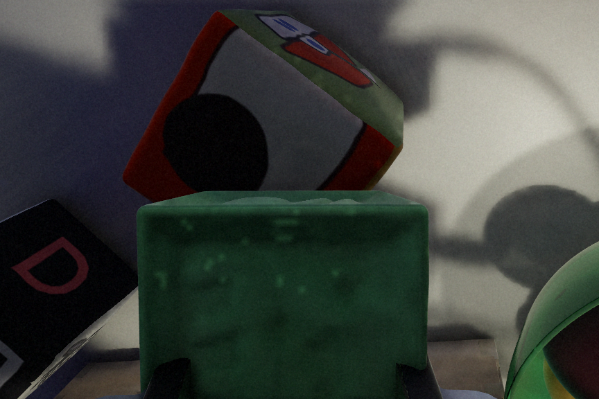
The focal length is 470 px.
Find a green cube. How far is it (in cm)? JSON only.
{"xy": [297, 334], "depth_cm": 9.1}
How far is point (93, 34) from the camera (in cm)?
25.1
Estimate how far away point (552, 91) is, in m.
0.206
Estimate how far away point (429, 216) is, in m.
0.241
